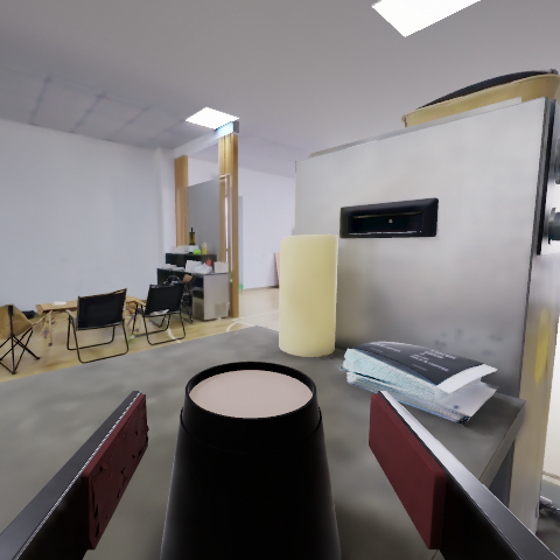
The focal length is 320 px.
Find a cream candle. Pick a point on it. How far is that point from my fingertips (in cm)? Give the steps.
Where the fingertips would meet: pixel (259, 419), depth ≈ 12.2 cm
Cream candle: pixel (307, 312), depth ≈ 37.9 cm
Forward = object depth - fingertip depth = 37.9 - 12.2 = 25.7 cm
Right of the fingertips ≈ 6.3 cm
Down from the fingertips ≈ -1.5 cm
Total distance = sqrt(forward^2 + right^2 + down^2) = sqrt(25.7^2 + 6.3^2 + (-1.5)^2) = 26.5 cm
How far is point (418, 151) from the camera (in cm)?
34.8
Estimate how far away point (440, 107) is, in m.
0.41
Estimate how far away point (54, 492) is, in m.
0.07
